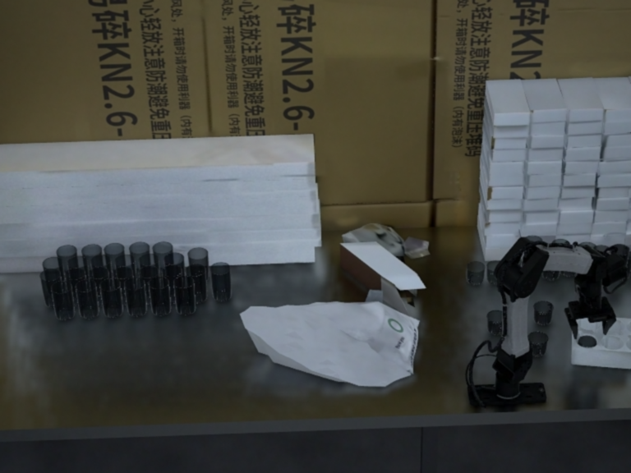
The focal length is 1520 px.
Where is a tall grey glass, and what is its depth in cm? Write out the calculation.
Pixel: (220, 274)
Edge pixels: (219, 262), (222, 301)
Apparent size = sqrt((222 - 219)**2 + (301 - 262)**2) = 39 px
True size ~ 11.1 cm
Distance from the camera = focal length * true size / apparent size = 1520 * 11.1 / 39 = 432.6 cm
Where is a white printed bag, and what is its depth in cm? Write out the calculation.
Pixel: (303, 343)
Edge pixels: (254, 344), (417, 344)
Apparent size = 417 - 254 = 163 px
True size ~ 43.7 cm
Distance from the camera = focal length * true size / apparent size = 1520 * 43.7 / 163 = 407.5 cm
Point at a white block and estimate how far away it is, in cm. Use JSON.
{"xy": [490, 231], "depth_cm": 437.0}
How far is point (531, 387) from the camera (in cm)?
394.2
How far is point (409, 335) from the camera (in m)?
4.07
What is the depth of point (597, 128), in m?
4.17
